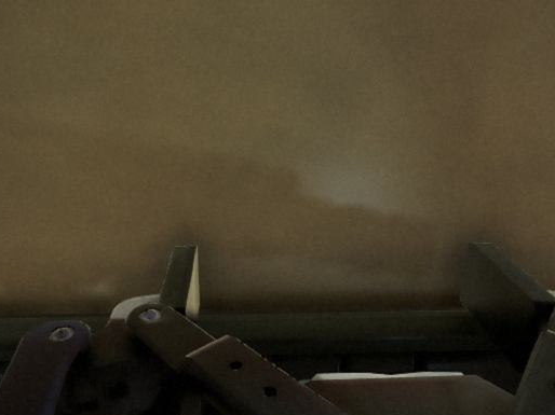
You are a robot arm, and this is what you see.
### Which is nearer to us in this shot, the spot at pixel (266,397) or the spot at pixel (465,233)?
The spot at pixel (266,397), it seems.

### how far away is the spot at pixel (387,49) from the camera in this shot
The depth is 146 mm.

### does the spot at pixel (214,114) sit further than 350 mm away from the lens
No.

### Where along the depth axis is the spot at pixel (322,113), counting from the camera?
151 mm or so.

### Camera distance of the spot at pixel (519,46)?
Depth: 149 mm.

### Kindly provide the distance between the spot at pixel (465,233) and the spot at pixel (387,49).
My estimate is 68 mm.

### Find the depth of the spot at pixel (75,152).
Looks like 147 mm.

